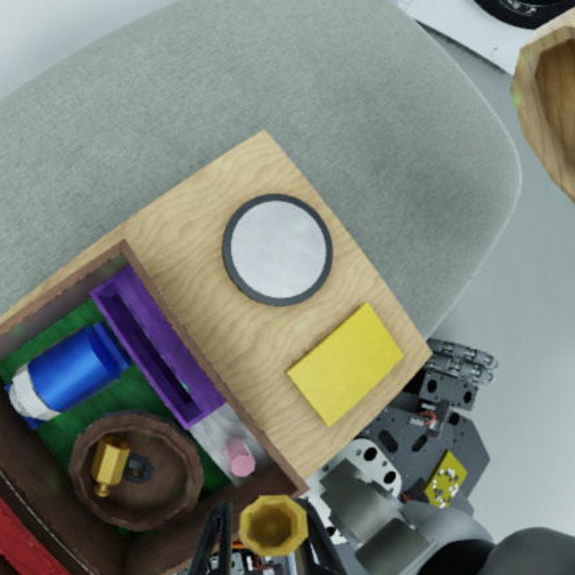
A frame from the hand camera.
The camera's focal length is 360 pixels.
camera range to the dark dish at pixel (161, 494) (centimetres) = 16.2
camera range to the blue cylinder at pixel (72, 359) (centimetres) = 13.4
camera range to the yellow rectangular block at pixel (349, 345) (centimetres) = 23.1
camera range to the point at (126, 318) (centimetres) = 18.3
